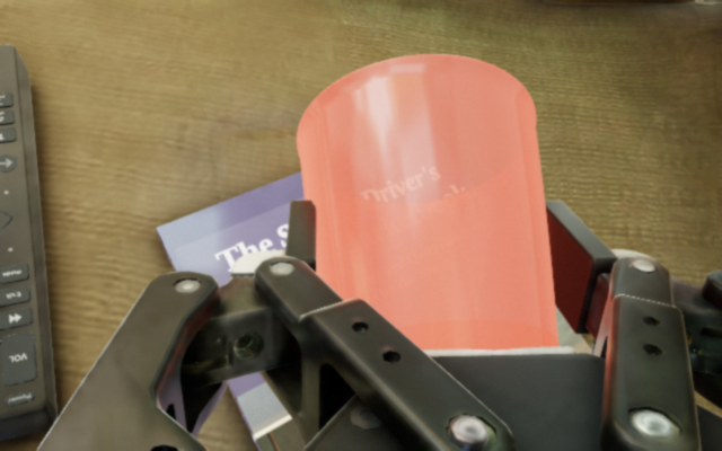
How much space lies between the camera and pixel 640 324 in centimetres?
10.0

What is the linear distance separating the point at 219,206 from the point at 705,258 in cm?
25.4

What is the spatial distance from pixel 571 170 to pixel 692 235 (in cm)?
7.1

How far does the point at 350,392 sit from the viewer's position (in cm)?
10.7

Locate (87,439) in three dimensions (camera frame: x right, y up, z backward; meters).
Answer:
(-0.037, -0.029, -0.077)

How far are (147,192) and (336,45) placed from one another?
14.5cm

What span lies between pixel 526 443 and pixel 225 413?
7.40 inches

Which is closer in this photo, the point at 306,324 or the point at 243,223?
the point at 306,324

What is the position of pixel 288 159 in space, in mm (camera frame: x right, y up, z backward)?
(-38, 35, -305)

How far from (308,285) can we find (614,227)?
0.25 m

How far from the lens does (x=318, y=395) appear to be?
10.3 centimetres

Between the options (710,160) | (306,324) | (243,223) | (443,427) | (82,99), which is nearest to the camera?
(443,427)

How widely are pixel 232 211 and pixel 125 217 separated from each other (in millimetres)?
50

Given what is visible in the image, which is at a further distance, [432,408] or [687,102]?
[687,102]

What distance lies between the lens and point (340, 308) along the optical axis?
101 millimetres

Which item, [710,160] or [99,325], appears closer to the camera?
[99,325]

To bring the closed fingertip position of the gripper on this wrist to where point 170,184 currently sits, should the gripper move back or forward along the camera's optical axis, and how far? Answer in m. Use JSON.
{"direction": "forward", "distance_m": 0.110}

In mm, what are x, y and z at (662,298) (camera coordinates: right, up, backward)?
(61, -15, -116)

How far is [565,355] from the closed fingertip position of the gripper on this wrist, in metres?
0.08

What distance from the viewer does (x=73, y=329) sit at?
245 millimetres

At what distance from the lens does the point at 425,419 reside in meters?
0.08

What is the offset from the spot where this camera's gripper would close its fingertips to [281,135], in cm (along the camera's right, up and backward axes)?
(-6.1, 4.7, -13.6)

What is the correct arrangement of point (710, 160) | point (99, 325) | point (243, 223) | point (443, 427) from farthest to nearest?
point (710, 160) > point (243, 223) > point (99, 325) > point (443, 427)

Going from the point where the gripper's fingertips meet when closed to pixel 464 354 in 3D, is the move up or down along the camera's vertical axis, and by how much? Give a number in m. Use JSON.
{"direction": "down", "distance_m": 0.024}

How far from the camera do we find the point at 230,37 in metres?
0.34

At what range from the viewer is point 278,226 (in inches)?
10.86

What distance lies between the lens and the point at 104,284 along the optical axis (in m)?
0.26
